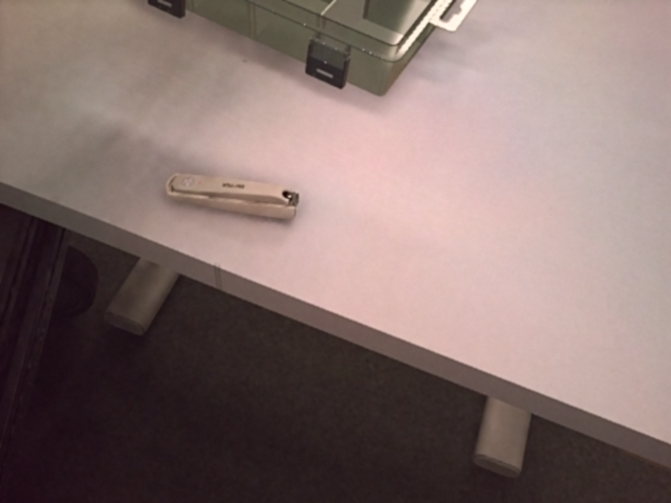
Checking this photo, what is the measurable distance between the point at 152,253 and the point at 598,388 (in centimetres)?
22.7

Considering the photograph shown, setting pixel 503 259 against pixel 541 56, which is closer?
pixel 503 259

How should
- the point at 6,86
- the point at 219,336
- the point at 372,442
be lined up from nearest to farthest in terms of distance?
the point at 6,86
the point at 372,442
the point at 219,336

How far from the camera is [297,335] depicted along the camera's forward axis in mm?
1008

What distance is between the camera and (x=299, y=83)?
39.0cm

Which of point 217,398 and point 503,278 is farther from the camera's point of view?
point 217,398

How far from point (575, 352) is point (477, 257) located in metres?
0.066

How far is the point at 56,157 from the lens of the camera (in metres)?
0.340

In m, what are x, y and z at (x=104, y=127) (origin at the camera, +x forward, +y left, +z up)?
(0.356, 0.129, 0.069)

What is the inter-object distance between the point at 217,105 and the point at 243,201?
0.263 ft

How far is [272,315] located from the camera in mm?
1023

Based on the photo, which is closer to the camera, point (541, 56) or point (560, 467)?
point (541, 56)

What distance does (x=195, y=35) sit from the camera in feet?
1.330

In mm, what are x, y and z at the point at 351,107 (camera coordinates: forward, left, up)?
(383, -10, 87)

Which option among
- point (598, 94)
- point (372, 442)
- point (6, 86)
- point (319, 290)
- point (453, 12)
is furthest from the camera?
point (372, 442)

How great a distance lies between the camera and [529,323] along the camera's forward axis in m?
0.312

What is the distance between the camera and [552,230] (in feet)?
1.136

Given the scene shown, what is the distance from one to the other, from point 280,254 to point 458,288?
9.1 cm

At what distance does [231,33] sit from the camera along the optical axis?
410 mm

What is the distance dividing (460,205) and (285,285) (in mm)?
109

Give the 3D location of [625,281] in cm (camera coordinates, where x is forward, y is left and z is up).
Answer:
(33.2, -15.1, -1.6)

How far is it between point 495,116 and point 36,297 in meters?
0.509

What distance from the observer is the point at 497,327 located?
0.309m
